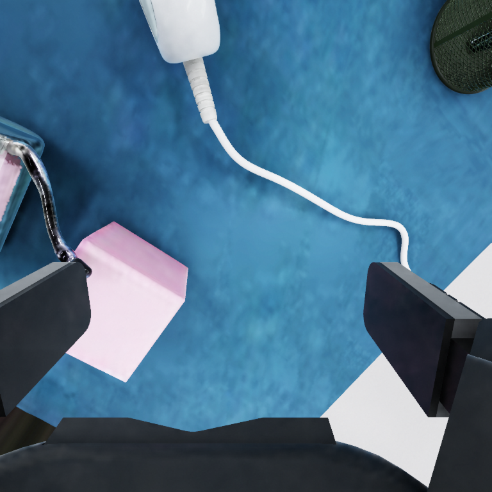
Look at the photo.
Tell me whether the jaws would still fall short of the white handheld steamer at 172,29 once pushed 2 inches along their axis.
yes
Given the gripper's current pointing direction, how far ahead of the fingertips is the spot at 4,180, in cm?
about 9.3 centimetres
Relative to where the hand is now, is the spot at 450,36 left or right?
right
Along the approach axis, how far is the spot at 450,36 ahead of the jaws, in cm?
about 16.8 centimetres
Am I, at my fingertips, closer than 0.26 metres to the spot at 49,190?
yes
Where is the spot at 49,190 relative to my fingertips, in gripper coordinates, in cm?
10.2 centimetres left, 2.3 centimetres up, 7.9 centimetres forward
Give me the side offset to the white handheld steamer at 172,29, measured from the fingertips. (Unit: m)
0.030 metres left
